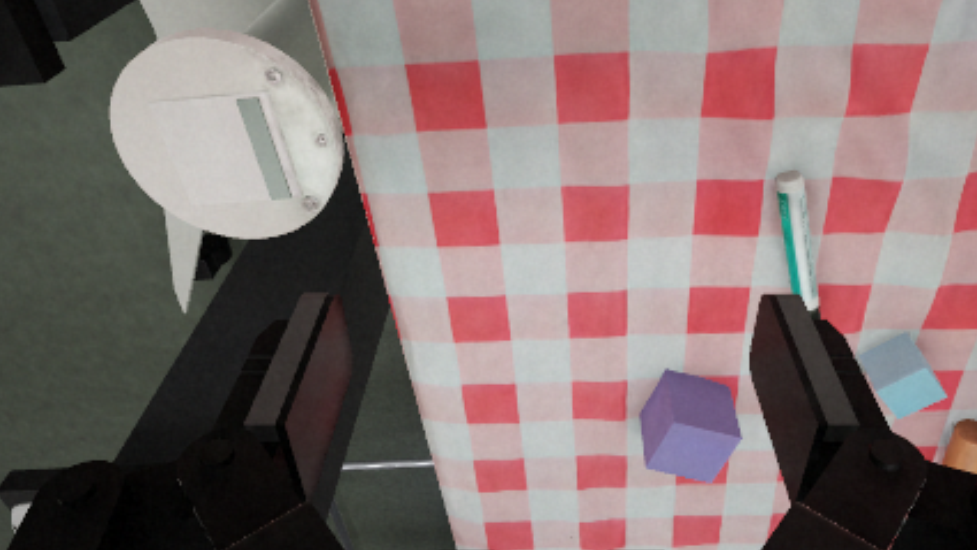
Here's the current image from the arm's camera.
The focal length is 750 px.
Judging by the image, how wide do you think the light blue cube at (911, 392) is? I'd say 3.7 centimeters.
What depth does the camera see the white marker at (801, 286) at? Estimated at 47.5 centimeters.
